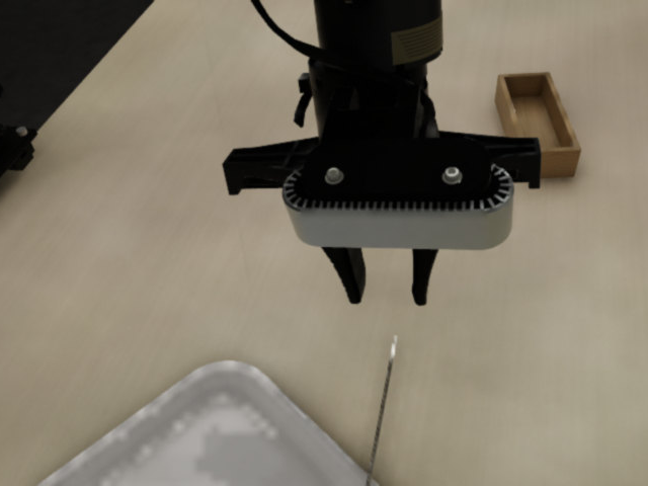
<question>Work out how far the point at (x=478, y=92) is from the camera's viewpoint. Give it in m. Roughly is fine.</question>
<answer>0.66 meters</answer>
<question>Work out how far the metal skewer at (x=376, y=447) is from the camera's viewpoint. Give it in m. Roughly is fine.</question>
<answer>0.39 meters</answer>
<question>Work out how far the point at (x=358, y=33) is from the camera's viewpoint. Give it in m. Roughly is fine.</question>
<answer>0.29 meters</answer>
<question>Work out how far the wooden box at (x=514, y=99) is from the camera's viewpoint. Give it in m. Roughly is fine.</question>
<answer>0.64 meters</answer>
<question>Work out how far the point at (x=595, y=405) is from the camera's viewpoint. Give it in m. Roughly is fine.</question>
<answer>0.42 meters</answer>
